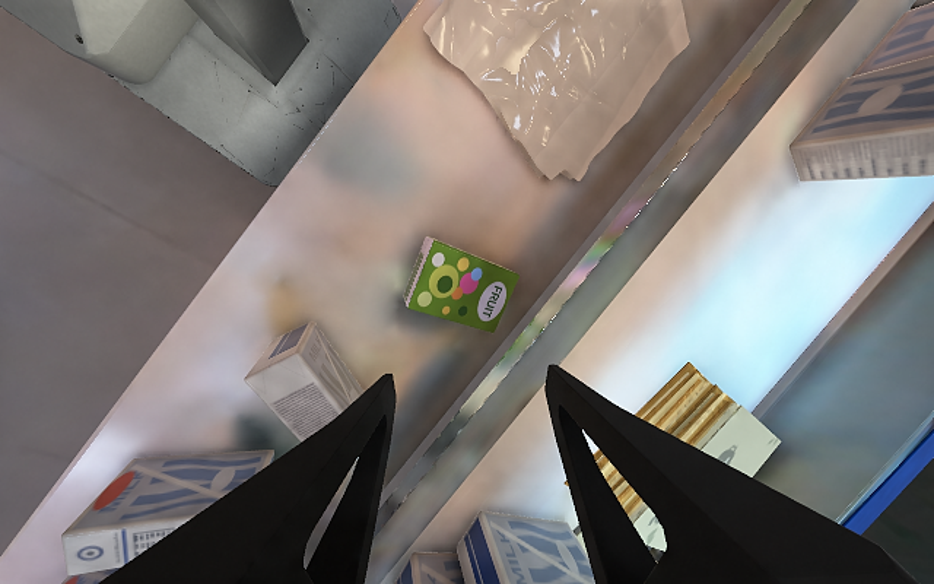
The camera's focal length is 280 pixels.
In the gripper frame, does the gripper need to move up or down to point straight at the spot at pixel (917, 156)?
Up.
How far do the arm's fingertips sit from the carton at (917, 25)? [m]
0.389 metres.
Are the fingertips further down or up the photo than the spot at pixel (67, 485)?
Up.
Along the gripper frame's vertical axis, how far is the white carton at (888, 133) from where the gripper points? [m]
Up by 0.092 metres.
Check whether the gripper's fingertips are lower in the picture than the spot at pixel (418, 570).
No.
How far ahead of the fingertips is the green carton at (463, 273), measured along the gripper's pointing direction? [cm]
14.7 centimetres.
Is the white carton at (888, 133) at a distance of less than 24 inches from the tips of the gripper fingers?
Yes.
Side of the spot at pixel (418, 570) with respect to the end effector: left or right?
Left.
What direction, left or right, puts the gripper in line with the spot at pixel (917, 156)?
Right.
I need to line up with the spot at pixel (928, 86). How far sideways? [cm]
Right by 27.6 centimetres.
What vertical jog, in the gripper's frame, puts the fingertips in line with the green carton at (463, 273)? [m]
Down by 0.015 metres.
